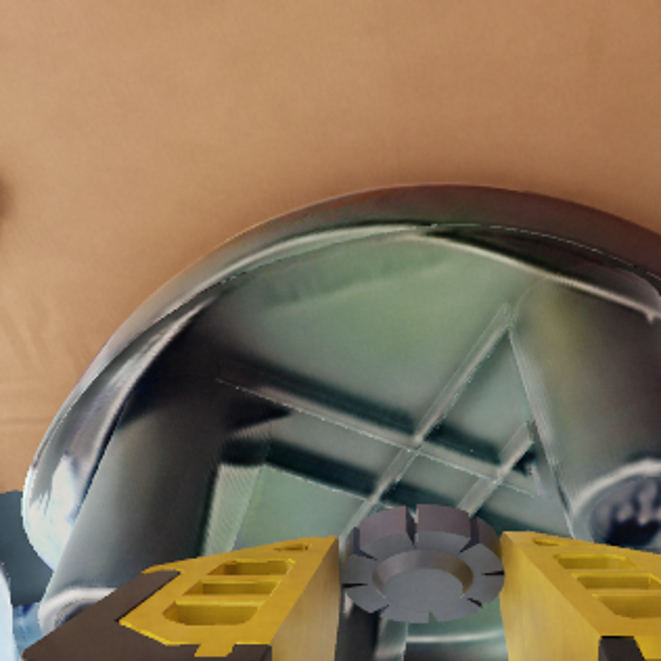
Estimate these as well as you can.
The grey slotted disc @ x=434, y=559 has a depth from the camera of 14.1 centimeters.
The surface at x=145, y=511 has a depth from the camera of 29.8 centimeters.
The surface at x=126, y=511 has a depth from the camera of 29.8 centimeters.
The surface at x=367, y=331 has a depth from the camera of 32.4 centimeters.
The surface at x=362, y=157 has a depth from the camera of 27.6 centimeters.
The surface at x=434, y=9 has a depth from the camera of 23.8 centimeters.
